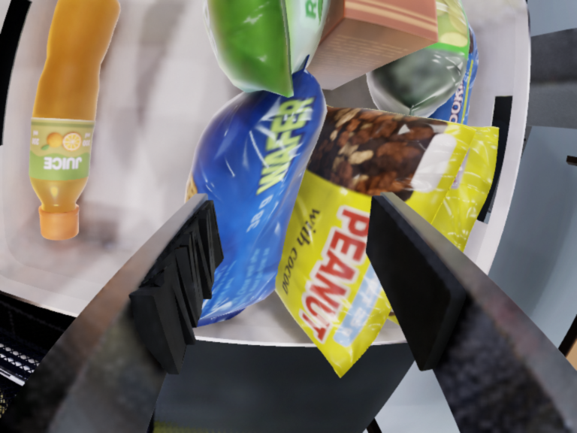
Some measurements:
Question: What is the lateral distance, with direction, from the gripper tips to the black utensil rack at (22, 347)?
Answer: Left 29.3 centimeters

Question: What is the lateral distance, with direction, from the gripper tips to the orange juice bottle at (56, 112)?
Answer: Left 13.6 centimeters

Question: What is the lateral distance, with direction, from the gripper tips to the point at (282, 263)?
Answer: Left 0.4 centimeters

Question: What is the lateral distance, with direction, from the gripper tips to the point at (123, 210)?
Answer: Left 12.0 centimeters

Question: What is the lateral distance, with direction, from the gripper tips to the point at (362, 37)?
Answer: Right 2.4 centimeters

Question: How far to go forward till I'm level with the black utensil rack at (22, 347)?
Answer: 5.5 centimeters

Question: how far is the orange juice bottle at (56, 112) in front of gripper along the direction its pointing
Answer: 6.1 centimeters

